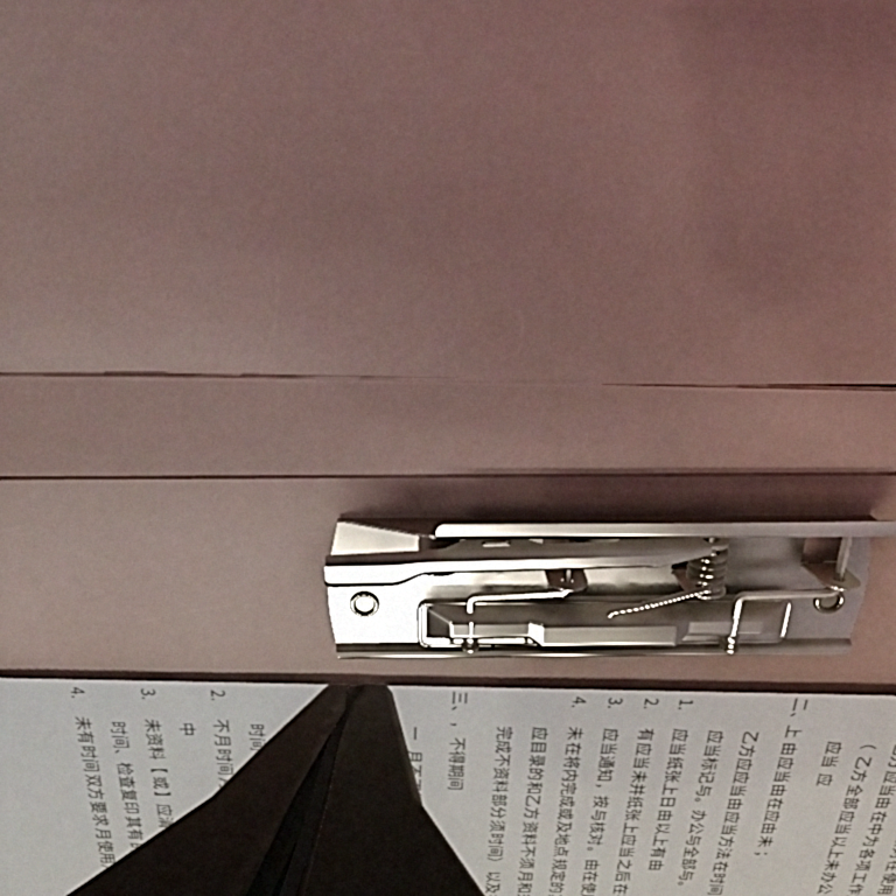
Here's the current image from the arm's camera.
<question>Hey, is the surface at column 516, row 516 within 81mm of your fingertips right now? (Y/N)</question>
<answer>Y</answer>
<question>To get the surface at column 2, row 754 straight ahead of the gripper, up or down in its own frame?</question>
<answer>In the gripper's frame, pointing straight at the surface at column 2, row 754 requires the gripper to move down.</answer>
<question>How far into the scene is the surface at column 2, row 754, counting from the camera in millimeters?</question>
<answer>Looks like 153mm.</answer>
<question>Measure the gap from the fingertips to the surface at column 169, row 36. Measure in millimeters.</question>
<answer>Around 98mm, I'd say.</answer>
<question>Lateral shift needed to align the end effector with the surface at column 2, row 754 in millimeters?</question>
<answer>Roughly 78mm to the left for the surface at column 2, row 754.</answer>
